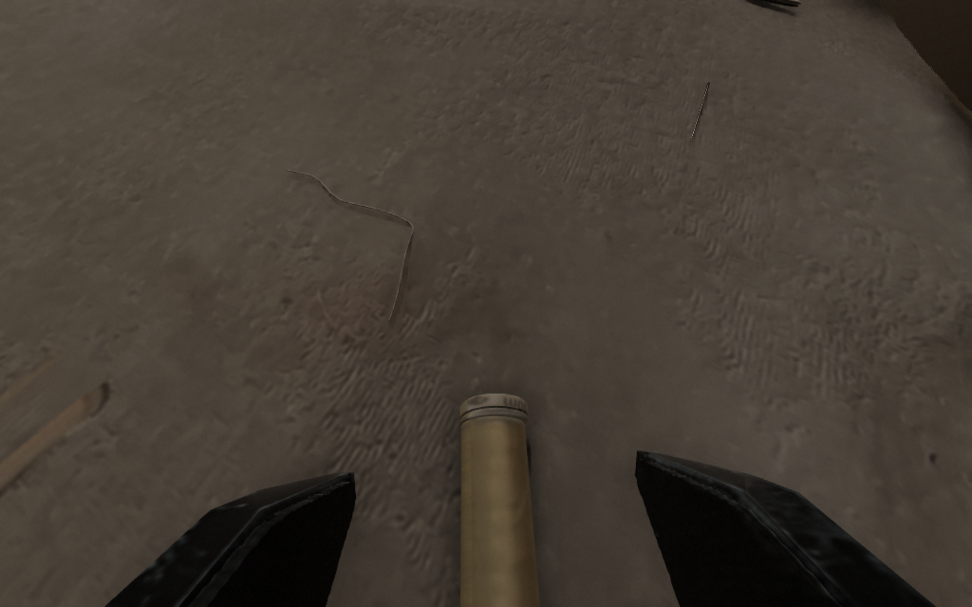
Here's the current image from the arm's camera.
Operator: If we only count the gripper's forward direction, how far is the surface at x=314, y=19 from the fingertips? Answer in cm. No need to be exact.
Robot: Around 16 cm
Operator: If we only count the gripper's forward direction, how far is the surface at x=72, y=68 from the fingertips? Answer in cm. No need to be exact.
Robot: Around 15 cm
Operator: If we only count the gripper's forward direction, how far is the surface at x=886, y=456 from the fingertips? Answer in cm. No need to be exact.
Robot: Around 2 cm
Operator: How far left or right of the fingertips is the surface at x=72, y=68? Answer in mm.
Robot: 220 mm to the left
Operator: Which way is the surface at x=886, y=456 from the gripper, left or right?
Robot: Right
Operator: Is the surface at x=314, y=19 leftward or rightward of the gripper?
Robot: Left
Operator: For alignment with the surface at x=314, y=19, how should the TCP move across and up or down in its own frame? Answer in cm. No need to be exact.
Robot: 9 cm to the left / 17 cm up
